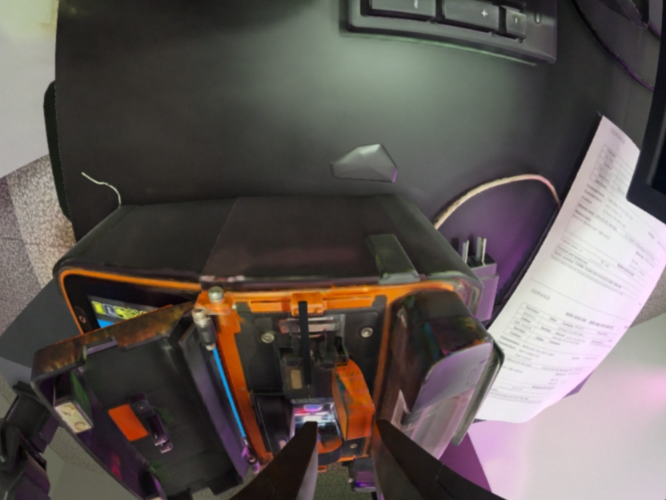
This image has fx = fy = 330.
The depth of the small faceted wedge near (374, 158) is 18.1 centimeters.
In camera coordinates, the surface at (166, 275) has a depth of 11.4 centimeters.
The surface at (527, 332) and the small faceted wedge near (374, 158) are 19.3 centimeters apart.
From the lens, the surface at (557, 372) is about 26.3 centimeters away.
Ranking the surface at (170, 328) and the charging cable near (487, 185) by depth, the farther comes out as the charging cable near (487, 185).
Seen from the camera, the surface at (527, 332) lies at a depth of 23.4 centimeters.
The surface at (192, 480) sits 14.7 centimeters from the camera.
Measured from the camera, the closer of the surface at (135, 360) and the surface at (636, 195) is the surface at (135, 360).
